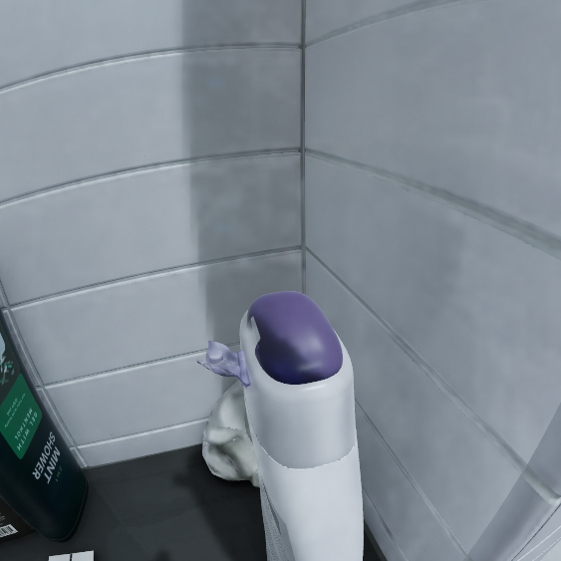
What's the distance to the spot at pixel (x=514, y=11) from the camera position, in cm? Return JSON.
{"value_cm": 7.7}
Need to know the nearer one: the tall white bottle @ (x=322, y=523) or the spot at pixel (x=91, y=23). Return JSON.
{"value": "tall white bottle @ (x=322, y=523)"}
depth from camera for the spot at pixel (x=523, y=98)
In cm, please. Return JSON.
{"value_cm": 8.4}
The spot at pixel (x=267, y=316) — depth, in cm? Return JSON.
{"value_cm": 11.0}
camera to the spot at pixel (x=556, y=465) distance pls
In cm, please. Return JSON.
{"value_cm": 8.6}
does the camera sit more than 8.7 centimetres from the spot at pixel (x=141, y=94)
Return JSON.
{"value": true}
